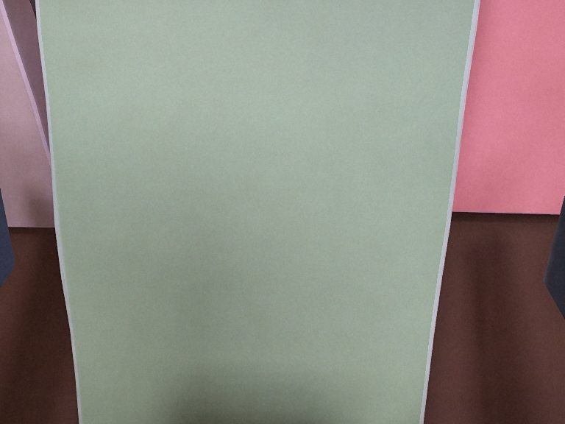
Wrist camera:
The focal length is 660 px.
**Question:** What's the 3D distance the spot at pixel <357, 285> to the spot at pixel <357, 228> in meters? Answer in a sentence.
**Answer:** I get 0.008 m.

**Question:** What's the 3D distance the spot at pixel <527, 333> to the spot at pixel <477, 165> in meters? Answer in a sentence.
**Answer:** I get 0.029 m.

**Question:** What's the 3D distance the spot at pixel <486, 295> to the spot at pixel <389, 227> in meters? Answer in a sentence.
**Answer:** I get 0.034 m.

